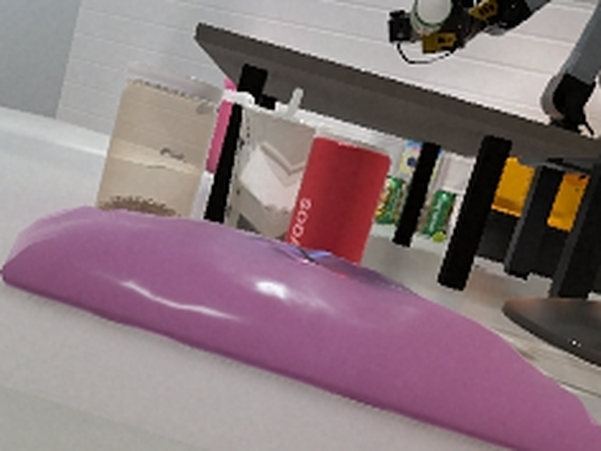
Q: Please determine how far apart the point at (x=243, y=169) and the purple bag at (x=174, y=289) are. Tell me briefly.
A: Somewhere around 256 mm.
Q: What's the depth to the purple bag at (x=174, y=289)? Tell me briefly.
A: It's 349 mm away.
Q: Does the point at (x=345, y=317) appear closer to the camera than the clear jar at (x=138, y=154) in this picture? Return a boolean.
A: true
